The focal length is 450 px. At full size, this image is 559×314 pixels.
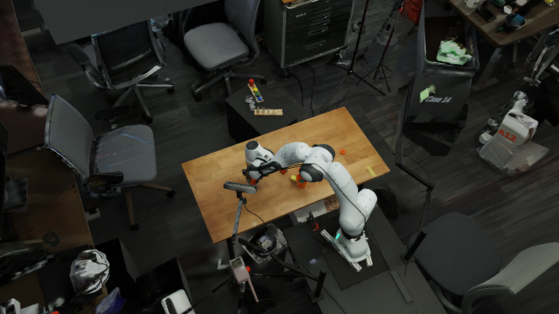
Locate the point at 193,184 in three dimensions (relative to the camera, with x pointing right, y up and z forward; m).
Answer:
(-0.536, -0.171, 2.821)

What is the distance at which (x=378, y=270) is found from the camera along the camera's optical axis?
97.83 inches

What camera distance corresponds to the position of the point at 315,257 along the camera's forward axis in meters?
2.53

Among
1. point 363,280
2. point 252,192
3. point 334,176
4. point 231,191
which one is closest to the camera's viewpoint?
point 334,176

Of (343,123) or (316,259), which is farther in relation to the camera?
(343,123)

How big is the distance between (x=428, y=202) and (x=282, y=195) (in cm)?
86.2

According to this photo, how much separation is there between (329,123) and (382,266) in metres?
1.07

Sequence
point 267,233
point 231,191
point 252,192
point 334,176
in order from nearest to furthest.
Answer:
point 334,176
point 252,192
point 231,191
point 267,233

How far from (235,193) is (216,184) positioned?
0.14m

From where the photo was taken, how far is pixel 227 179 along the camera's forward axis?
111.96 inches

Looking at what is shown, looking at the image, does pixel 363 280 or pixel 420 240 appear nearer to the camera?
pixel 420 240

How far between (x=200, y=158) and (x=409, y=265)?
144.0 centimetres

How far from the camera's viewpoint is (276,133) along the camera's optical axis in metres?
3.06

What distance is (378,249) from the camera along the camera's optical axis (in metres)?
2.55

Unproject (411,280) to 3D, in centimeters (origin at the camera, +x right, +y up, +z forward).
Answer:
(72.5, -67.7, 246.9)

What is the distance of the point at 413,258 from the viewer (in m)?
2.53

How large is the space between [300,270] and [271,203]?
61.5 centimetres

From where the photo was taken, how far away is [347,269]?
97.75 inches

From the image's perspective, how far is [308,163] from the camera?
84.91 inches

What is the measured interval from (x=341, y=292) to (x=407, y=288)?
364mm

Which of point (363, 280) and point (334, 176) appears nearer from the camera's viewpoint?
point (334, 176)

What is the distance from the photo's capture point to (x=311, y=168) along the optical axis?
7.007ft

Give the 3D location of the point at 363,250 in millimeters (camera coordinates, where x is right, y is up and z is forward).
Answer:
(458, -509, 2452)
